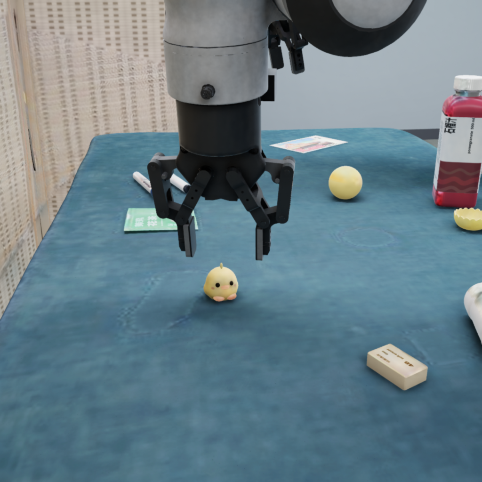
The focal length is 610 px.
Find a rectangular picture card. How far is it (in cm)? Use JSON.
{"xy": [313, 143], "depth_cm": 127.6}
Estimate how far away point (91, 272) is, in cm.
69.2
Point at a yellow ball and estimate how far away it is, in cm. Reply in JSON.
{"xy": [342, 187], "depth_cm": 91.1}
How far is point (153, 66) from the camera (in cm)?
139.6
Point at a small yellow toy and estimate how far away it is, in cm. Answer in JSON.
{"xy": [225, 279], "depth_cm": 62.0}
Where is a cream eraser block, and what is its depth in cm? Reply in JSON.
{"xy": [388, 365], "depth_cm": 49.3}
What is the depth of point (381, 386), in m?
0.488
